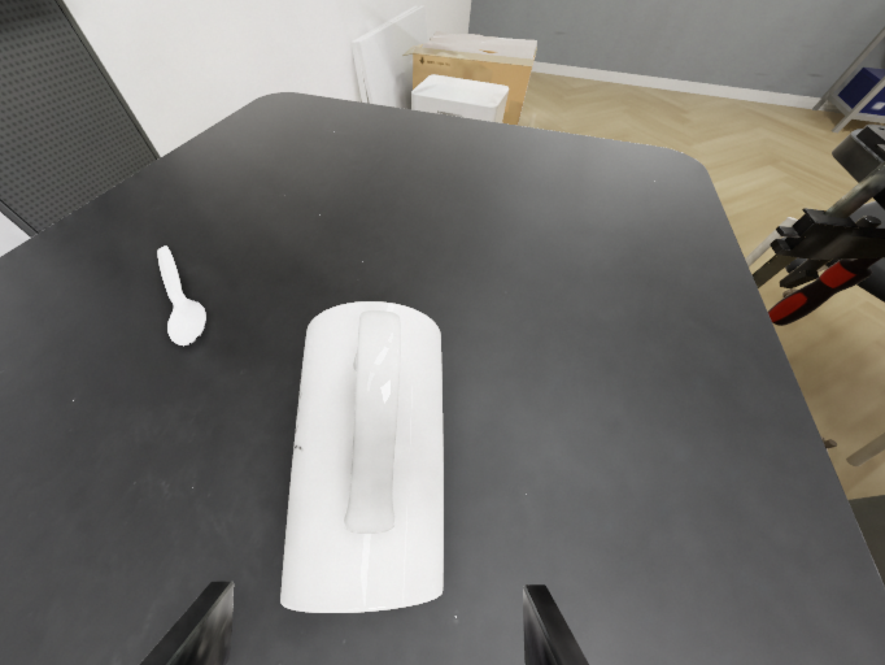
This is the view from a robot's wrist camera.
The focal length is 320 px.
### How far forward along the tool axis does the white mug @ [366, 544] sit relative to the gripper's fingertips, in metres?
Something like 0.013 metres.

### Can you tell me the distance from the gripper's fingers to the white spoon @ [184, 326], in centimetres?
My estimate: 25.0 centimetres.

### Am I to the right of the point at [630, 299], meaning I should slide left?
No.

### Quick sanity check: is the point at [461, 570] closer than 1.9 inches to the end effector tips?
No.

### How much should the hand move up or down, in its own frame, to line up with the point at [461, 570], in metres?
You'd move 0.038 metres down.

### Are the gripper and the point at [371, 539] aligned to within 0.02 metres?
Yes.

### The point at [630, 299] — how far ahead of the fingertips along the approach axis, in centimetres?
17.0 centimetres more.

